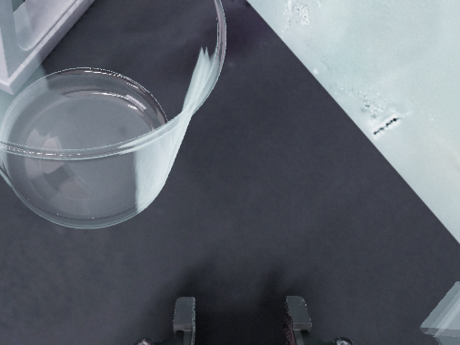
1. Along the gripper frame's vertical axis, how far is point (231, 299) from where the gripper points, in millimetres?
The up/down offset of point (231, 299) from the tool axis, in the gripper's own frame, is 17 millimetres down.
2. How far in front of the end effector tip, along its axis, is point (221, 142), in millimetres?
Along the gripper's pointing direction, point (221, 142) lies ahead of the fingertips by 92 millimetres.
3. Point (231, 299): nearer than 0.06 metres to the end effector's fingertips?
Yes.
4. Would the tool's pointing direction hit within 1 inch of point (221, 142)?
No.
